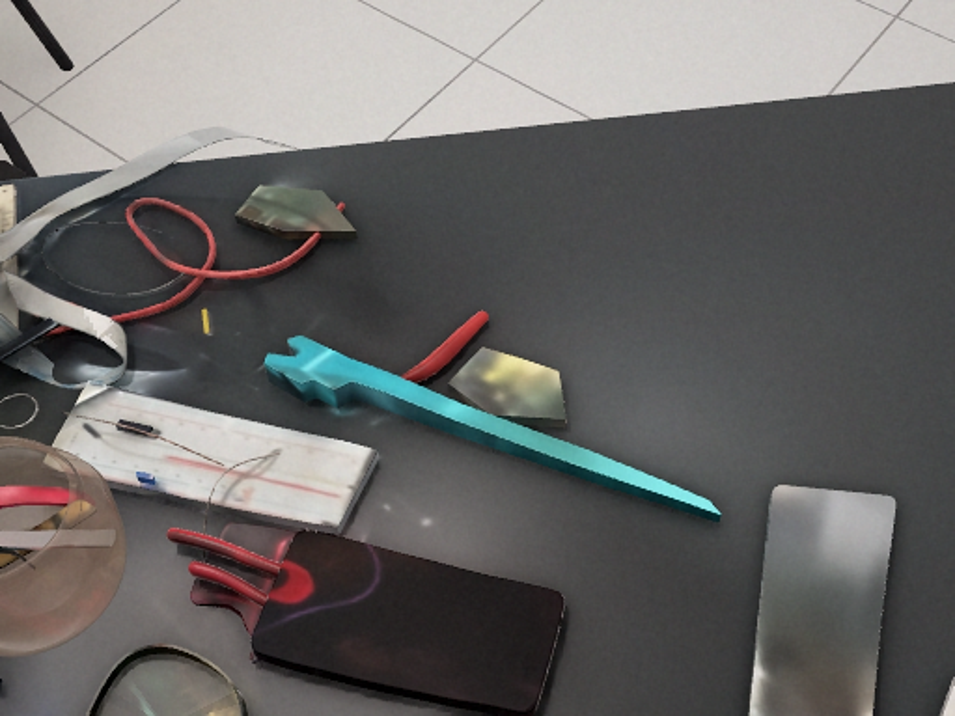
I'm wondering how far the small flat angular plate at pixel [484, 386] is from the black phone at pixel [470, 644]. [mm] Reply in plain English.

Just about 156 millimeters.

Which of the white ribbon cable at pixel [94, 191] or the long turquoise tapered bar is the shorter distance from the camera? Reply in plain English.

Should be the long turquoise tapered bar.

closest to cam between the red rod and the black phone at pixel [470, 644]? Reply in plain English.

I'd say the black phone.

